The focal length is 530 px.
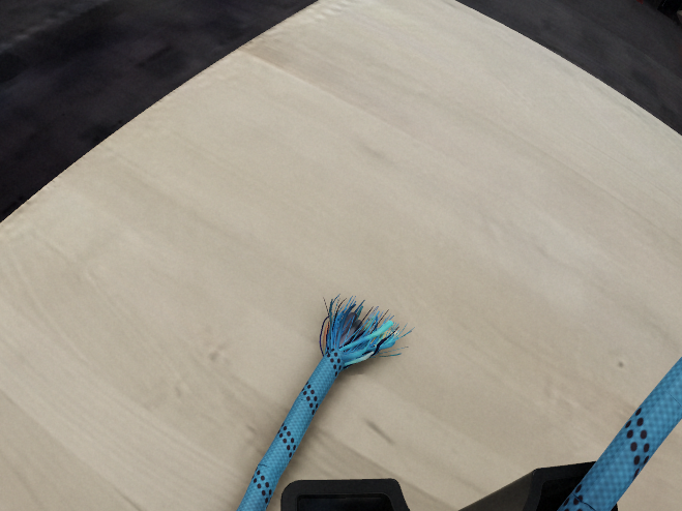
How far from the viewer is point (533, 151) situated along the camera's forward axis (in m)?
0.463

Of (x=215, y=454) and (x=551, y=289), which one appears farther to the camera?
(x=551, y=289)

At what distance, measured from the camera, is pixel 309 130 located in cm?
40.0

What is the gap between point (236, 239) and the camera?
0.322m

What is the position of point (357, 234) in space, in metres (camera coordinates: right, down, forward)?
(0.011, -0.014, 0.349)

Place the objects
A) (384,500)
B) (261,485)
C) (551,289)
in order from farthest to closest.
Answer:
(551,289) > (261,485) > (384,500)

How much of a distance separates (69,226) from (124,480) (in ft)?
0.528

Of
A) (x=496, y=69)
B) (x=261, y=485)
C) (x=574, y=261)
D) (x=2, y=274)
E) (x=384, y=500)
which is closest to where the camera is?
(x=384, y=500)

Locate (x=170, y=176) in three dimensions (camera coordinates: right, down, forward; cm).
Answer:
(-11.4, -5.4, 34.0)

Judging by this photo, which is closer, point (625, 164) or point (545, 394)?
point (545, 394)

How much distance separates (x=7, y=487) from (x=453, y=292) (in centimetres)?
28.4

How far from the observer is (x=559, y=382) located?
318mm

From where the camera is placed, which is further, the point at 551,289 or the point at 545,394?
the point at 551,289

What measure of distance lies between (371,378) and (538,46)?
53.2cm

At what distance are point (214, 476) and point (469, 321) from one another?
0.597 feet

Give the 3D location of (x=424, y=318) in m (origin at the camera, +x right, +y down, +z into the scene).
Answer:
(0.052, 0.038, 0.322)

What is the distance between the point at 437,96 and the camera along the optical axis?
1.559 ft

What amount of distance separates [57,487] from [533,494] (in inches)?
8.23

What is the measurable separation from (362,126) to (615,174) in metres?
0.269

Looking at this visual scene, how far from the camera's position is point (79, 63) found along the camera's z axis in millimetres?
1681

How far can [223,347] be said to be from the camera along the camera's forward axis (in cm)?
27.8

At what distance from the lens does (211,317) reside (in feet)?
0.940

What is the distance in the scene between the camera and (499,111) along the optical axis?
0.490 m
